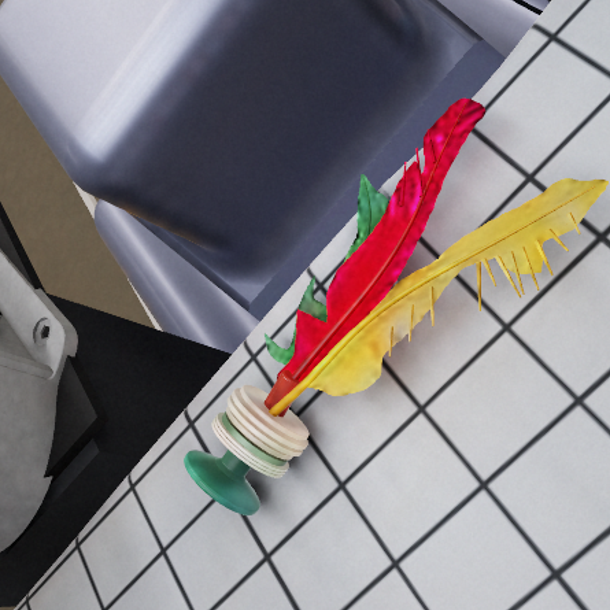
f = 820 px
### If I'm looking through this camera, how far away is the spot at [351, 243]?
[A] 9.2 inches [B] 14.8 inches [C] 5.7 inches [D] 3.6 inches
[B]

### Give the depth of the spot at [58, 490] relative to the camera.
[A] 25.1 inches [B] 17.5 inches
[B]

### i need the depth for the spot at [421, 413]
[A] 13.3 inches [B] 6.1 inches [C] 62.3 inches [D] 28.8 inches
[A]

